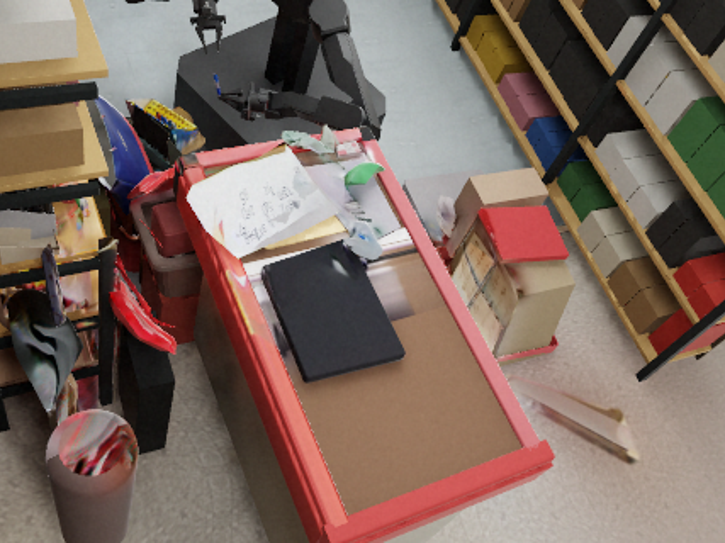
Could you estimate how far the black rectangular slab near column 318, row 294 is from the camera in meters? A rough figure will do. 1.8
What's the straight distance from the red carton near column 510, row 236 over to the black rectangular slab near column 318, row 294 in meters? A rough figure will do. 1.0
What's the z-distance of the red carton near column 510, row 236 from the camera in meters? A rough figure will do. 2.6
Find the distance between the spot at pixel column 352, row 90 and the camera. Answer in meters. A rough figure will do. 2.3
